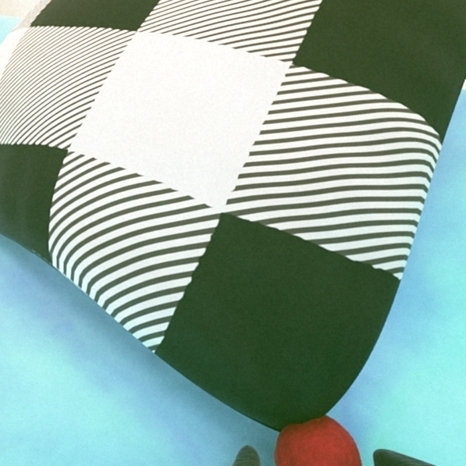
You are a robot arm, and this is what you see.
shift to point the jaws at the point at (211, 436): Left by 39 mm; up by 1 mm
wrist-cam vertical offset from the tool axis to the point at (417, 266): Up by 78 mm
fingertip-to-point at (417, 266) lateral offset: Right by 91 mm
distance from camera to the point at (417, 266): 216 mm
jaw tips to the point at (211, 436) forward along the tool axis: 16 mm
